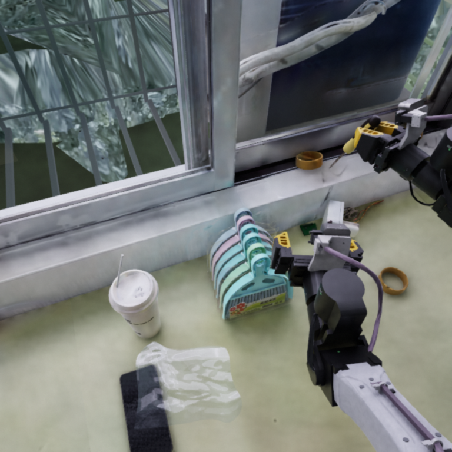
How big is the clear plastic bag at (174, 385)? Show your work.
Physical size ≈ 19.6 cm
Opposite edges: (137, 385), (234, 385)
Apparent size = 234 − 137 = 97 px
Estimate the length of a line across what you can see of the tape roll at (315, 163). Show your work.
Physical size ≈ 6.6 cm
Opposite edges: (296, 160), (322, 160)
Apparent size = 322 − 296 = 26 px
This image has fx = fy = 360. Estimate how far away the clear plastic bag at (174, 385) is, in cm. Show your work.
Depth = focal length × physical size / apparent size = 360 × 19.6 / 97 = 72.7 cm
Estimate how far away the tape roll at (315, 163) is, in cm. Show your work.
Depth = focal length × physical size / apparent size = 360 × 6.6 / 26 = 91.4 cm
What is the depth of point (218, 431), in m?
0.69
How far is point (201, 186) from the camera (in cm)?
85.9
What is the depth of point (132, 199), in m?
0.81
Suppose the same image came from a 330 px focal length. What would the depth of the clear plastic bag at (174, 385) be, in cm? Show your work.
Depth = focal length × physical size / apparent size = 330 × 19.6 / 97 = 66.7 cm
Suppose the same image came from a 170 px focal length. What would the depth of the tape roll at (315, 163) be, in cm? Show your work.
Depth = focal length × physical size / apparent size = 170 × 6.6 / 26 = 43.2 cm
